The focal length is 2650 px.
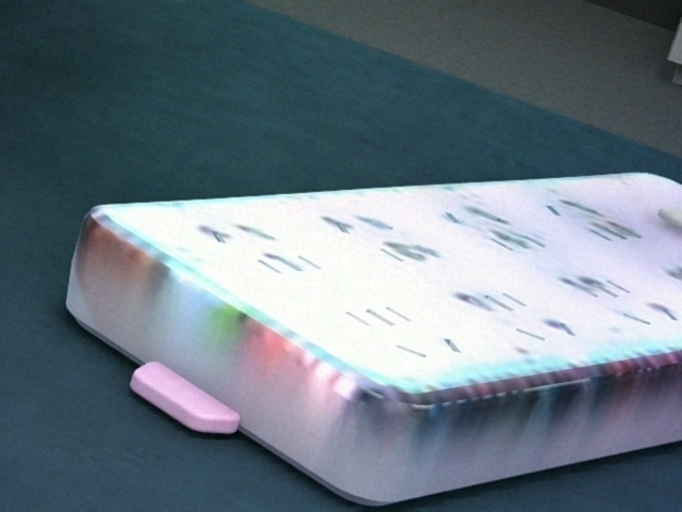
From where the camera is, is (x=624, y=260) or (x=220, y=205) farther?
(x=624, y=260)

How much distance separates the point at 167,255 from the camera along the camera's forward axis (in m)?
0.56

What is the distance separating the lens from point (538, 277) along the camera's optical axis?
61.8cm

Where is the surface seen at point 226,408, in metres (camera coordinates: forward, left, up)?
(0.542, 0.023, -0.031)

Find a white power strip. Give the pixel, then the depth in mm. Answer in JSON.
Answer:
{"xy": [580, 276], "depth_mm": 629}

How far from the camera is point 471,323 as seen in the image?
57.3 cm

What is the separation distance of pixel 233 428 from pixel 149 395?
0.02 meters

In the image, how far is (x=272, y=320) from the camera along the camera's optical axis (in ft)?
1.76

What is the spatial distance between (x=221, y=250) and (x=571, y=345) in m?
0.08

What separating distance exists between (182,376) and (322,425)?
0.04m

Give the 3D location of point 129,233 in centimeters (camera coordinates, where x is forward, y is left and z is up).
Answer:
(56.1, 4.5, 0.5)

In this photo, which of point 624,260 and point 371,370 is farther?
point 624,260

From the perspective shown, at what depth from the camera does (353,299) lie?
0.56m

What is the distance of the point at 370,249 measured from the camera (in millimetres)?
601

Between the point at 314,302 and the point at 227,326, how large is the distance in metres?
0.02

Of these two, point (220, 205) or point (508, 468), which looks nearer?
point (508, 468)

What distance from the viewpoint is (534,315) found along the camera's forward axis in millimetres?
591

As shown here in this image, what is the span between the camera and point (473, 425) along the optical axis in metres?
0.54
